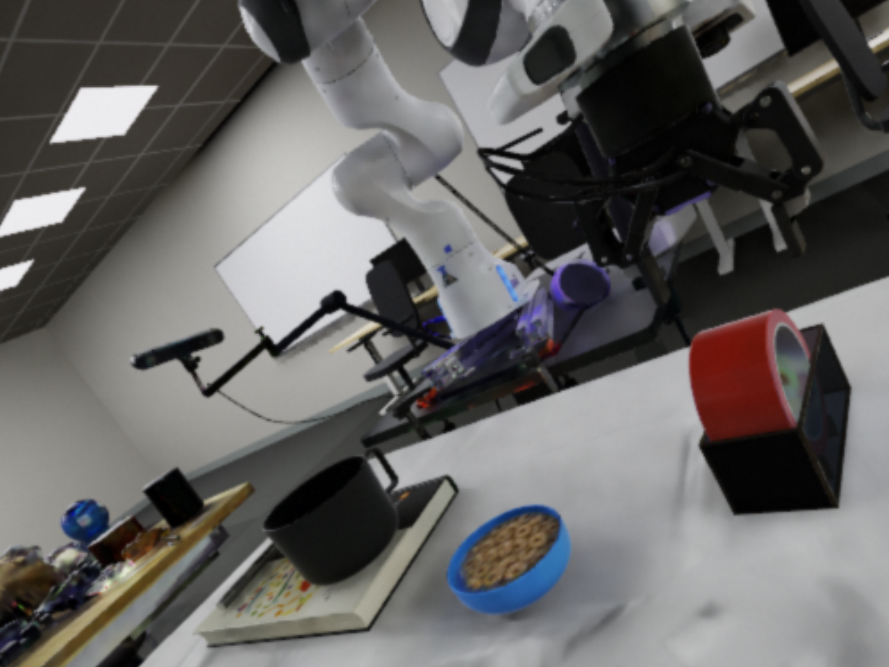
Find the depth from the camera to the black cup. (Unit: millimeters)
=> Approx. 538 mm
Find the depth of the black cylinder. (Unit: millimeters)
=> Approx. 1078 mm
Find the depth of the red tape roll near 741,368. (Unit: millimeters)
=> Approx. 342 mm
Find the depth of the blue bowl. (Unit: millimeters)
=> Approx. 431 mm
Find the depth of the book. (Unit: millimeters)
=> Approx. 603 mm
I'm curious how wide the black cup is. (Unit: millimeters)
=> Approx. 154 mm
